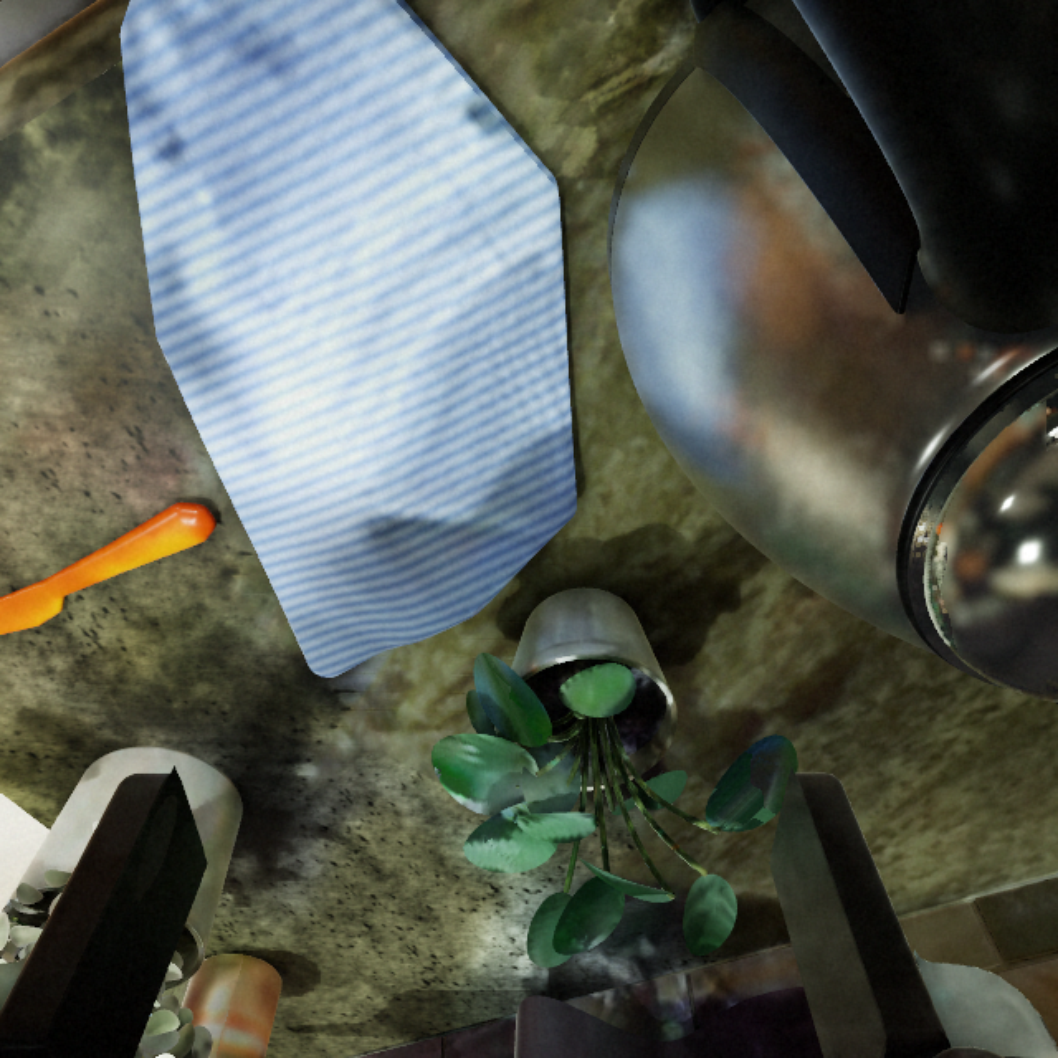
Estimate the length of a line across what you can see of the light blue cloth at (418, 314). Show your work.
Physical size ≈ 15.8 cm
Opposite edges: (160, 348), (565, 295)
Apparent size = √((565 - 160)² + (348 - 295)²) = 408 px
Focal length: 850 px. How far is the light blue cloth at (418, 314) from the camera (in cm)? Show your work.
Depth = focal length × physical size / apparent size = 850 × 15.8 / 408 = 32.9 cm
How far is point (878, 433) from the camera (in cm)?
15.4
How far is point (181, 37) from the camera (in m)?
0.273
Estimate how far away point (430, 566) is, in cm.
37.9
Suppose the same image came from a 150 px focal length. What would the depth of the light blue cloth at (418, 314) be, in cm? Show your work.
Depth = focal length × physical size / apparent size = 150 × 15.8 / 408 = 5.8 cm
